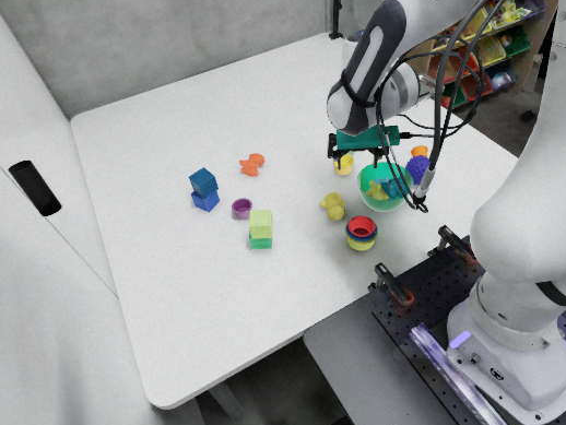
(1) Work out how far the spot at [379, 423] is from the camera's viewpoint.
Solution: 0.644 m
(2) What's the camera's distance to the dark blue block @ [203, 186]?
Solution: 1.075 m
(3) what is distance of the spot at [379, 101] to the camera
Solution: 0.640 m
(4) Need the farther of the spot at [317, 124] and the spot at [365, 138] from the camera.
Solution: the spot at [317, 124]
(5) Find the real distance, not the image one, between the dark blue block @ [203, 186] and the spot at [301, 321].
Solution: 0.457 m
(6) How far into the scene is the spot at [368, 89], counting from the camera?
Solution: 0.616 m
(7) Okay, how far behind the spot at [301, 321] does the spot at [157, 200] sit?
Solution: 0.304 m
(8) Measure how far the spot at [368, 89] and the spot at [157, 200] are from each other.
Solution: 0.794 m
